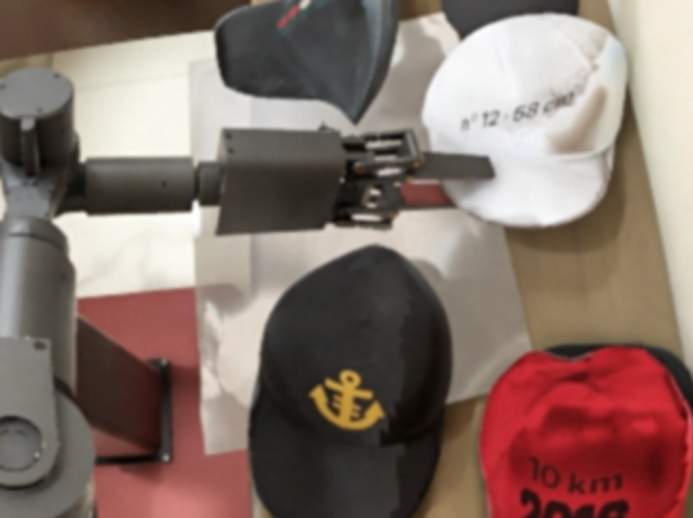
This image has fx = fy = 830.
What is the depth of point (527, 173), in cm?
71.4
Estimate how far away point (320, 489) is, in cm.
62.8
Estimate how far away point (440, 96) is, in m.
0.751
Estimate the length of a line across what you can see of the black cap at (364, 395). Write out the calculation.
Physical size: about 16.1 cm
Endpoints: (256, 380), (445, 407)
Apparent size = sqrt((445 - 256)^2 + (407 - 380)^2) = 191 px
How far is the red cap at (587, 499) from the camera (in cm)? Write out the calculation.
Physical size: about 16.2 cm
Endpoints: (486, 499), (686, 499)
Apparent size = 686 - 486 = 200 px
Distance = focal length * physical size / apparent size = 830 * 16.2 / 200 = 67.2 cm
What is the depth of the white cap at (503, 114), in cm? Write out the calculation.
Physical size: about 17.6 cm
Endpoints: (426, 99), (613, 136)
Apparent size = sqrt((613 - 426)^2 + (136 - 99)^2) = 191 px
Distance = focal length * physical size / apparent size = 830 * 17.6 / 191 = 76.5 cm
